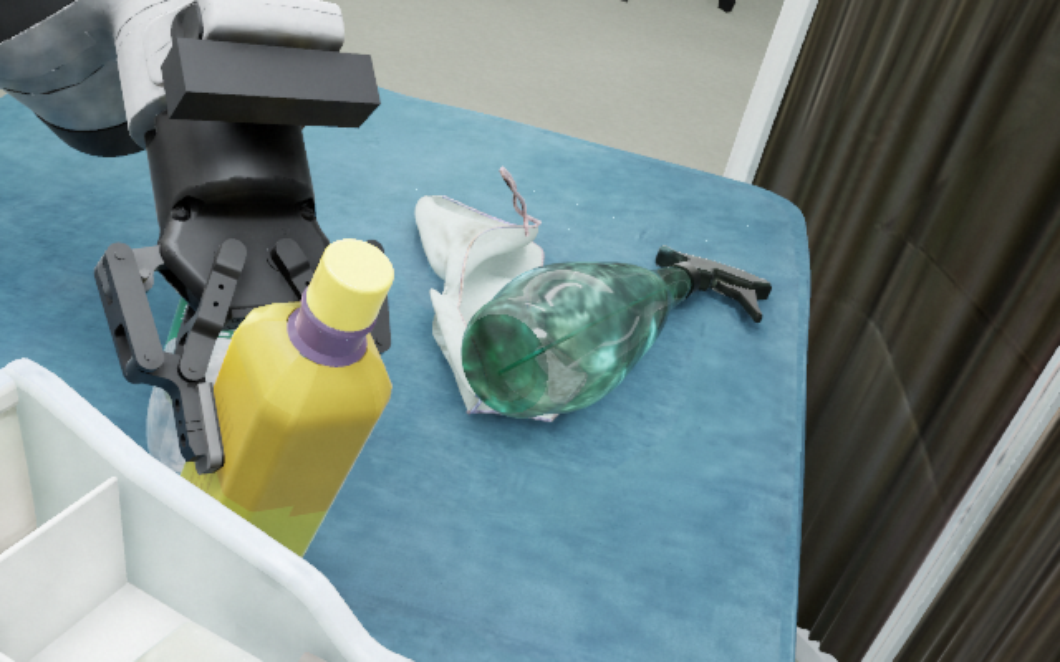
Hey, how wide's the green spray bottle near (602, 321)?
9.2 cm
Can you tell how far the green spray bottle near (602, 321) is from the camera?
70.4 cm
